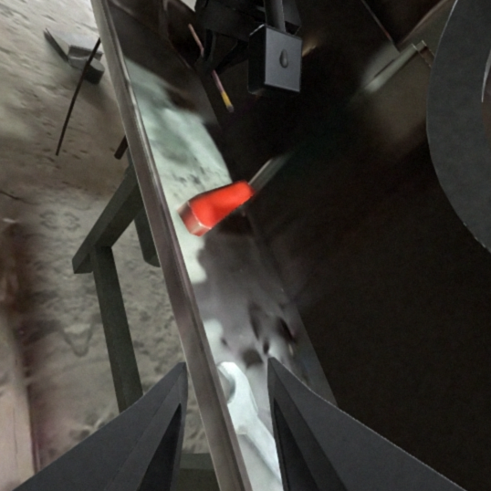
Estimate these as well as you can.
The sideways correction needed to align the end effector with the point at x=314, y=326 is 8.9 centimetres to the right.
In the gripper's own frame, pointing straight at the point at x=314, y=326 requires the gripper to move down.
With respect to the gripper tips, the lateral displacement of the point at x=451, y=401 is 17.0 centimetres to the right.
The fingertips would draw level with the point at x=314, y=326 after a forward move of 15.0 centimetres.
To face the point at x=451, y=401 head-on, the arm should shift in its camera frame down.
